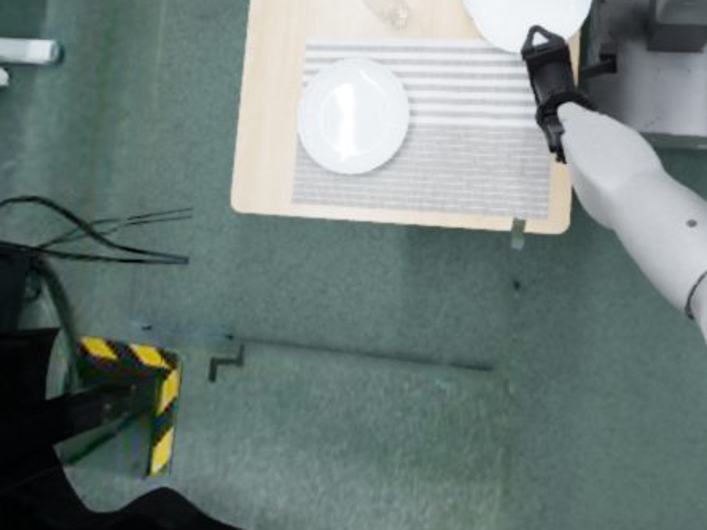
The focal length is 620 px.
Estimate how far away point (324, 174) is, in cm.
109.0
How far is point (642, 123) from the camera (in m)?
1.411
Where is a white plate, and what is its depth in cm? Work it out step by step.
Pixel: (351, 104)
Opposite edges: (353, 58), (353, 173)
Span in pixels = 173 - 58 = 115 px
Physical span: about 20.0 cm
Depth = focal length * physical span / span in pixels = 620 * 20.0 / 115 = 107.8 cm
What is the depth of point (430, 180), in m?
1.056
